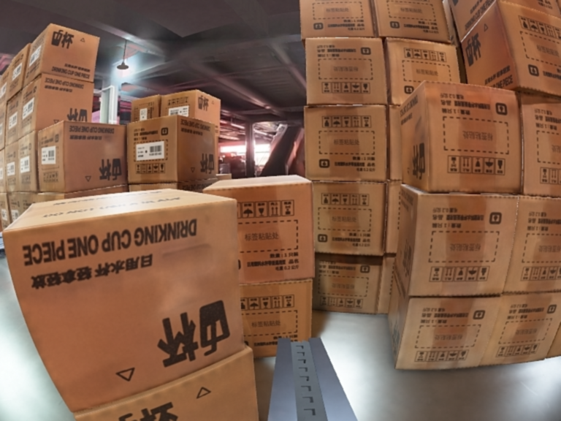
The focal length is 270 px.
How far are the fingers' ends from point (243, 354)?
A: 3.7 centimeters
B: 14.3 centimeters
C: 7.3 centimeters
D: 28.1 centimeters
B
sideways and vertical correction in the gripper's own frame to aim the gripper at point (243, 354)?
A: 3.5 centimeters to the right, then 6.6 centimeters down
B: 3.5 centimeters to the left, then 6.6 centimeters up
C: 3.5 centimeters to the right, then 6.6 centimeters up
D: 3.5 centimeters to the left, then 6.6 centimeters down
D
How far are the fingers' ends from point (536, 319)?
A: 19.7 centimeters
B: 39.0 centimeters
B
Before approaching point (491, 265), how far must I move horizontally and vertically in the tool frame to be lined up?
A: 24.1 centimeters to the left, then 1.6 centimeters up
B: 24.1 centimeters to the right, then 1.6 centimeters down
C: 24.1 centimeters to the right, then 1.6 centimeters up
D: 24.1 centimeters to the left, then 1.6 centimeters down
B
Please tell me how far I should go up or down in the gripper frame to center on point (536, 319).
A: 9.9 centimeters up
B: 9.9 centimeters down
B
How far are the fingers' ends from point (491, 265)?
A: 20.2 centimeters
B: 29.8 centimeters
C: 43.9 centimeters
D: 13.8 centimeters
B
